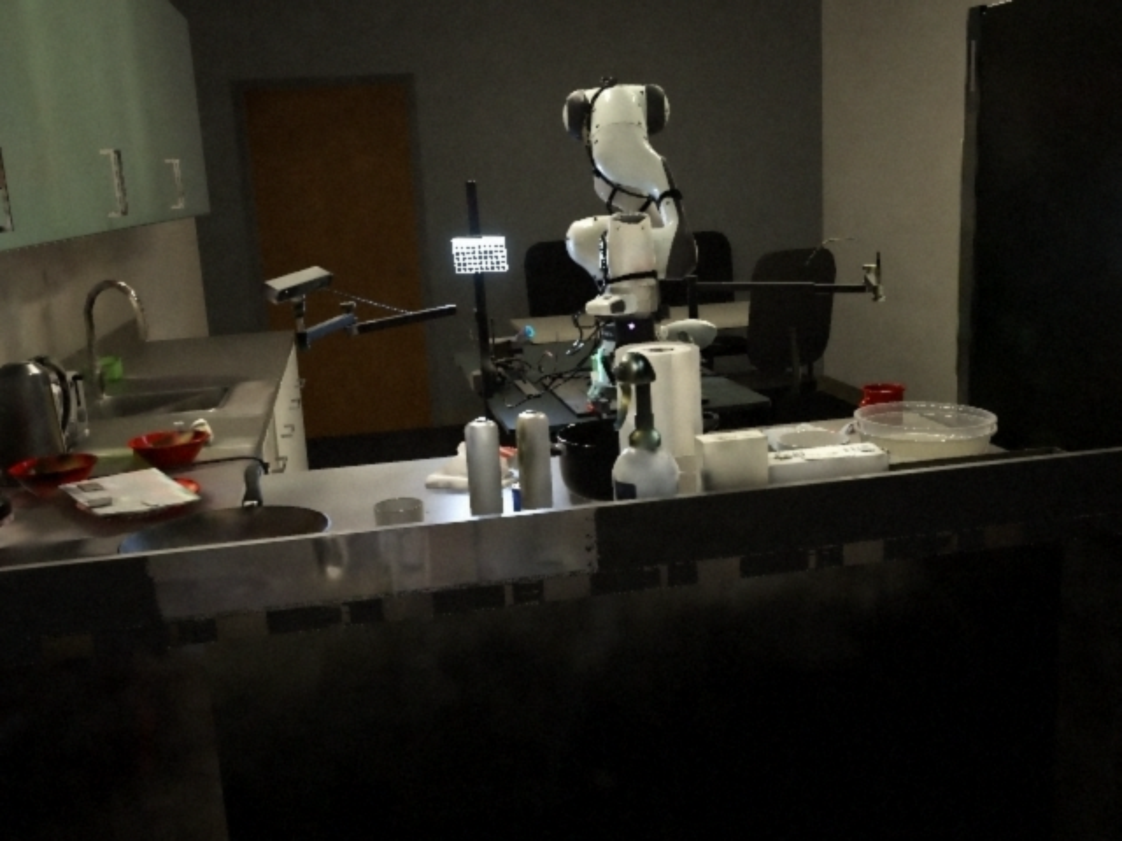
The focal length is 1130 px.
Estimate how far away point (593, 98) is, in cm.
228.3
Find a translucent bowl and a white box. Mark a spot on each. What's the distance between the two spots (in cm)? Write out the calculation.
Translucent bowl: pixel (914, 414), depth ≈ 226.9 cm
White box: pixel (724, 456), depth ≈ 166.2 cm
Offset across the image ≈ 47.4 cm
Depth offset = 226.9 - 166.2 = 60.7 cm
Total distance = √(offset across the image² + depth offset²) = √(47.4² + 60.7²) = 77.0 cm
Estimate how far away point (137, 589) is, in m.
1.52
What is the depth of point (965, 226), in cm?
239.1
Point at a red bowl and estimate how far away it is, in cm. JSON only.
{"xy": [76, 470], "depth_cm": 221.7}
